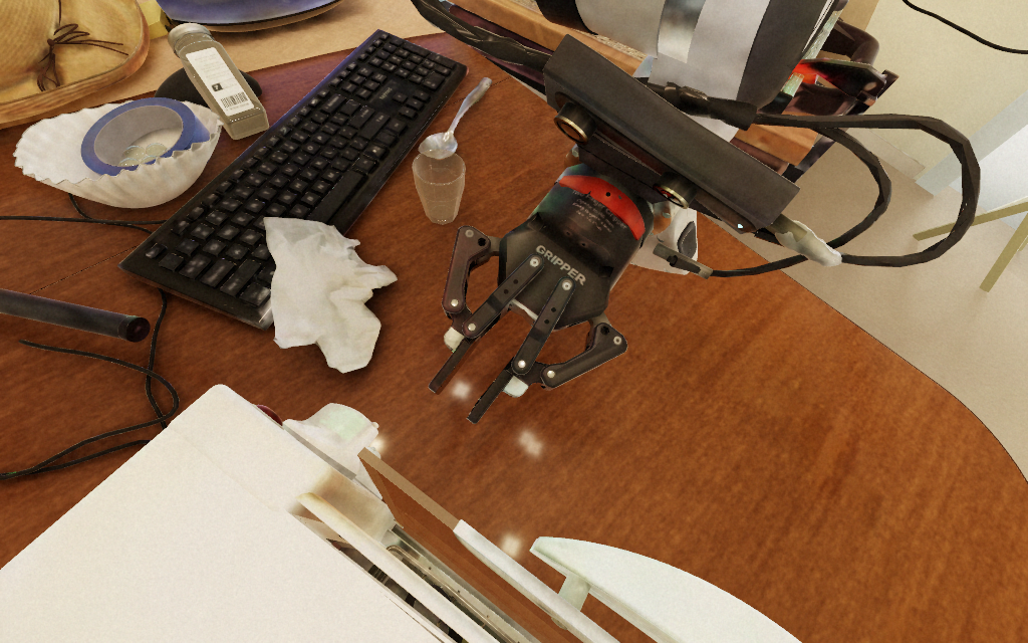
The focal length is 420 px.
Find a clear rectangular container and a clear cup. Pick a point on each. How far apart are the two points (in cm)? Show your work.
Clear rectangular container: pixel (236, 105), depth: about 44.5 cm
Clear cup: pixel (441, 172), depth: about 43.3 cm
Difference in the image plane: about 23.4 cm
Depth difference = 44.5 - 43.3 = 1.2 cm
Straight-line distance = sqrt(difference in the image plane^2 + depth difference^2) = sqrt(23.4^2 + 1.2^2) = 23.4 cm
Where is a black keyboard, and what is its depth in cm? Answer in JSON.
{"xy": [330, 187], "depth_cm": 43.7}
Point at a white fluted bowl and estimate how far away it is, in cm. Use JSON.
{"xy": [61, 141], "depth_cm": 41.6}
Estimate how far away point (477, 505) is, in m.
0.32
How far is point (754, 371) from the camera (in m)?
0.40
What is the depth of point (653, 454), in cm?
35.0
